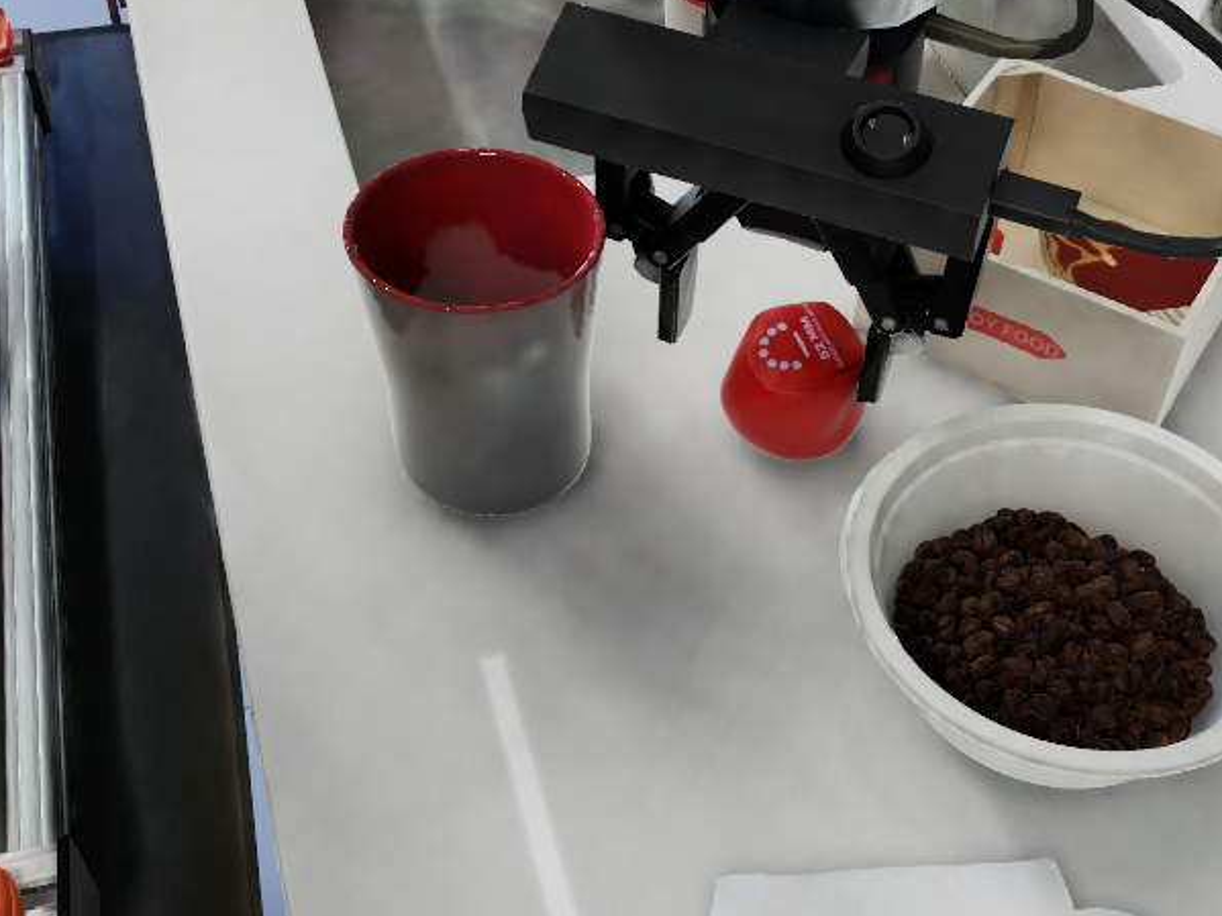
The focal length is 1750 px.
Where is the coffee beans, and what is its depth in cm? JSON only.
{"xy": [1041, 584], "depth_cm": 60.8}
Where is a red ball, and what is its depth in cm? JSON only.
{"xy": [810, 349], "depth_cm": 65.8}
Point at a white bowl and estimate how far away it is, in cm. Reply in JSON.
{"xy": [1133, 474], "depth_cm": 62.7}
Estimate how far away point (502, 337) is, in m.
0.577
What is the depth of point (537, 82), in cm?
49.1
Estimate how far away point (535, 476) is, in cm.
64.2
